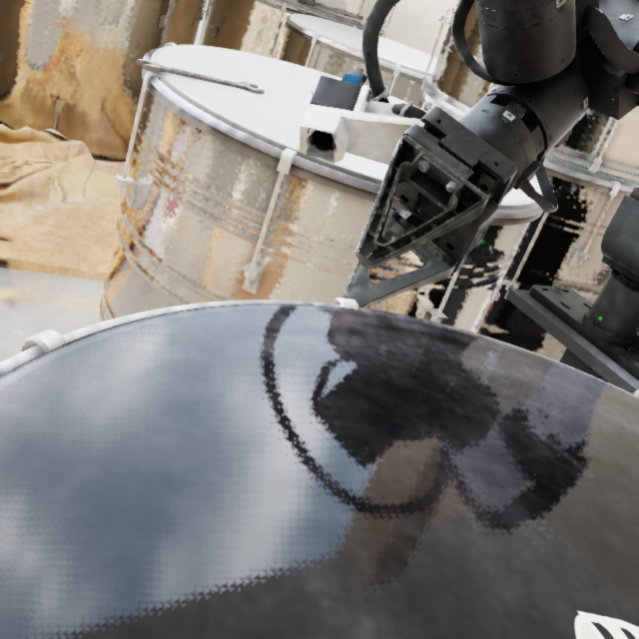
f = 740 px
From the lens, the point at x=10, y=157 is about 148.9cm away.
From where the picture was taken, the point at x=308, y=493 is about 24.0cm away.
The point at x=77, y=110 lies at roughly 168.6cm from the camera.
